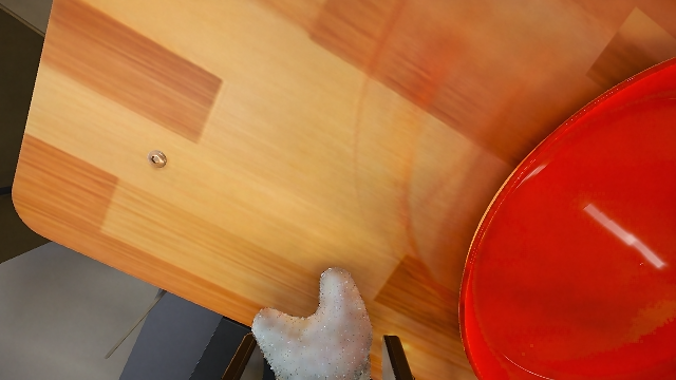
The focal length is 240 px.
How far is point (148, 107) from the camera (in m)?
0.099
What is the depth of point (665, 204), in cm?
10.6
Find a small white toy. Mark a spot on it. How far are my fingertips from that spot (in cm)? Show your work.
Where the fingertips would meet: pixel (323, 347), depth ≈ 11.3 cm
Small white toy: pixel (290, 348), depth ≈ 8.3 cm
Forward = object depth - fingertip depth = 8.3 - 11.3 = -3.0 cm
Right of the fingertips ≈ -1.0 cm
Down from the fingertips ≈ -1.9 cm
Straight-line distance = √(forward² + right² + down²) = √((-3.0)² + (-1.0)² + (-1.9)²) = 3.7 cm
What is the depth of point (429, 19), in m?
0.092
